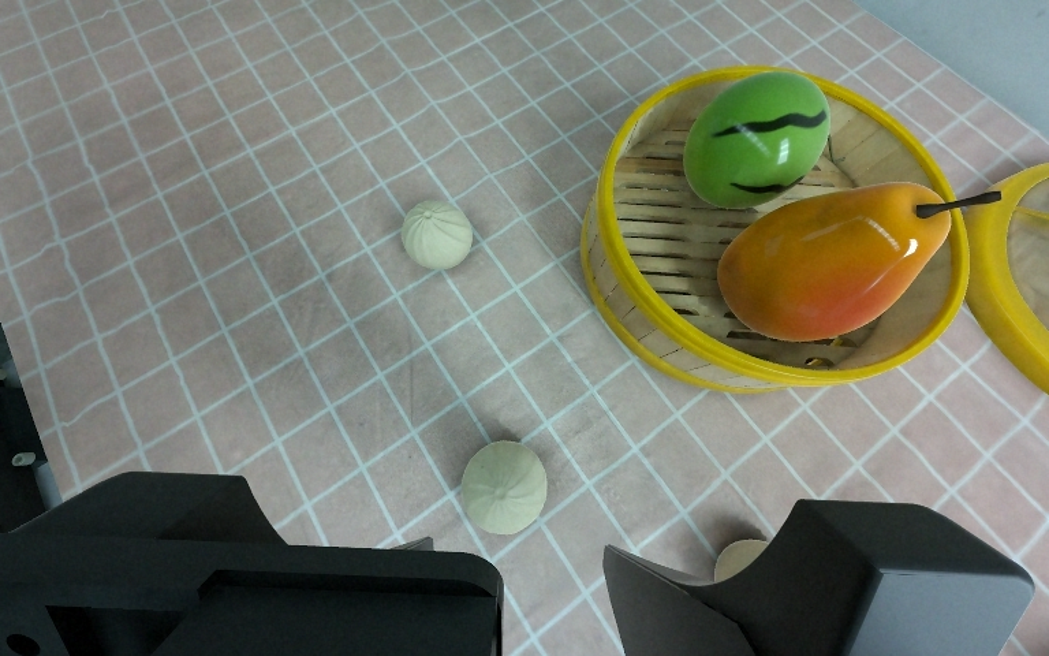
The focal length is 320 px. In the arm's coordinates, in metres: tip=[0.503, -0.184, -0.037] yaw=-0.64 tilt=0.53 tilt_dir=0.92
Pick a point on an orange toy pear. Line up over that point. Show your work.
Orange toy pear: at (854, 280)
Where the gripper would land: (519, 518)
Offset right in the picture: about 0.151 m
Offset up in the picture: about 0.122 m
Picture right, in the arm's axes = (cos(yaw), sin(yaw)) = (cos(-0.64), sin(-0.64)) = (0.802, -0.597)
Picture up, in the arm's axes = (-sin(yaw), cos(yaw)) = (0.597, 0.802)
Move = offset right * picture right + offset up * picture up = 0.151 * (0.802, -0.597) + 0.122 * (0.597, 0.802) = (0.194, 0.008) m
New position = tip + move = (0.503, -0.184) + (0.194, 0.008) = (0.697, -0.176) m
Length of the move = sqrt(0.194^2 + 0.008^2) = 0.194 m
Lined up before moving (within 0.02 m)? 0.194 >= 0.02, so no
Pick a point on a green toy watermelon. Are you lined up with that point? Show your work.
Green toy watermelon: at (753, 125)
Where the gripper would land: (519, 518)
Offset right in the picture: about 0.119 m
Offset up in the picture: about 0.213 m
Picture right, in the arm's axes = (cos(yaw), sin(yaw)) = (cos(-0.64), sin(-0.64)) = (0.802, -0.597)
Picture up, in the arm's axes = (-sin(yaw), cos(yaw)) = (0.597, 0.802)
Move = offset right * picture right + offset up * picture up = 0.119 * (0.802, -0.597) + 0.213 * (0.597, 0.802) = (0.223, 0.100) m
New position = tip + move = (0.503, -0.184) + (0.223, 0.100) = (0.726, -0.084) m
Length of the move = sqrt(0.223^2 + 0.100^2) = 0.244 m
Lined up (within 0.02 m)? 0.244 >= 0.02, so no
